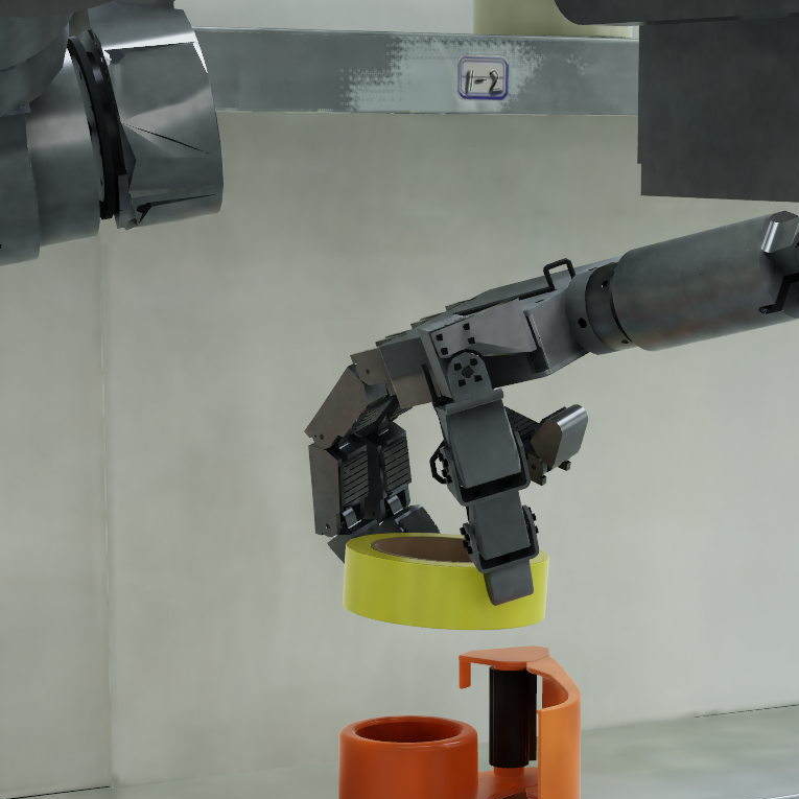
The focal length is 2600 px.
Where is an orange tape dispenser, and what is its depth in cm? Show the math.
Pixel: (402, 769)
Edge pixels: (339, 733), (580, 751)
Size in pixels = sqrt((580 - 339)^2 + (751 - 733)^2) = 242 px
Physical size: about 12.7 cm
Distance = focal length * physical size / size in pixels = 2600 * 12.7 / 242 = 136.4 cm
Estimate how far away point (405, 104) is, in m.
1.231
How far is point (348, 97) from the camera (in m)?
1.215
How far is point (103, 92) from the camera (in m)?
0.878
